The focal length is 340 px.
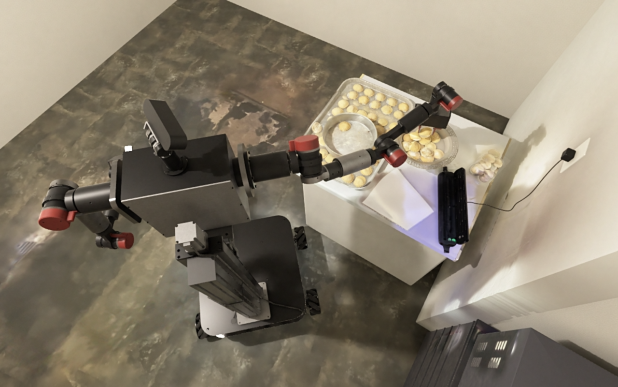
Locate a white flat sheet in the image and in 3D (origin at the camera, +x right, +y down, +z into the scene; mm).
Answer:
(382,198), at (324, 22, 1490)

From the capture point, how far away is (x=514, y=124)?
2.337m

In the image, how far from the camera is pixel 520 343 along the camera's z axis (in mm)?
995

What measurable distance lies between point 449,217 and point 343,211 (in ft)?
1.674

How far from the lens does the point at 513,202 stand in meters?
1.437

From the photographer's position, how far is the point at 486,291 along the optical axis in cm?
119.5

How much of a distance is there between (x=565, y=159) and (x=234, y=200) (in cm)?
106.1

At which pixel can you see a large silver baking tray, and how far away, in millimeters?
[349,87], 1774 millimeters

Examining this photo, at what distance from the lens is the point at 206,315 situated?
1.775 meters

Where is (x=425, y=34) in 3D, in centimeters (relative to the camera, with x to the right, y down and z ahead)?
(85.3, -116.4, 247.7)

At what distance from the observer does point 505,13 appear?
6.818 feet

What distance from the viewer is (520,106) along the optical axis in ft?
8.229

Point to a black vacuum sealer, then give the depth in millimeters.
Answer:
[447, 193], 1466 millimeters

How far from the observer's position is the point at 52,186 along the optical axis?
994mm

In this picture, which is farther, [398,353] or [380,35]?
[380,35]

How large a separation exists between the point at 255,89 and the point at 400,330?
212.2cm

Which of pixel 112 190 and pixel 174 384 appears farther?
pixel 174 384

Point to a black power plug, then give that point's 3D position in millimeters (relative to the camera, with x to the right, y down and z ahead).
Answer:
[569, 154], at (830, -124, 1077)

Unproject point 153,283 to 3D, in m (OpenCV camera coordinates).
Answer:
(-0.993, 0.571, 2.159)

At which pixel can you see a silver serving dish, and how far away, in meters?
[446,146], 1.505 meters

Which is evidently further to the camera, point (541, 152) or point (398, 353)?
point (398, 353)

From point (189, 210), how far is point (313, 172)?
389mm
